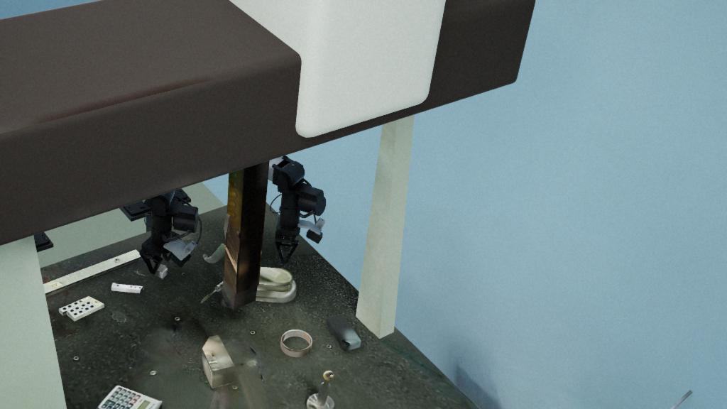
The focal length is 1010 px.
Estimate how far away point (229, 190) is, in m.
2.486
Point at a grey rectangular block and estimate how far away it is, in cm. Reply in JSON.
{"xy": [346, 342], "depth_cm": 275.6}
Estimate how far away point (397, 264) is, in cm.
271.4
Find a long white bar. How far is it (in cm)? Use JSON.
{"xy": [70, 280], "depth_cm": 284.3}
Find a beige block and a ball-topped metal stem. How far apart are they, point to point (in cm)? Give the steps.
Beige block: pixel (216, 366), depth ≈ 257.9 cm
Ball-topped metal stem: pixel (320, 400), depth ≈ 255.4 cm
Offset across the image ≈ 27.9 cm
Depth offset = 257.9 - 255.4 = 2.5 cm
Straight-line distance = √(offset across the image² + depth offset²) = √(27.9² + 2.5²) = 28.0 cm
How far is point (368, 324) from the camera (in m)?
2.848
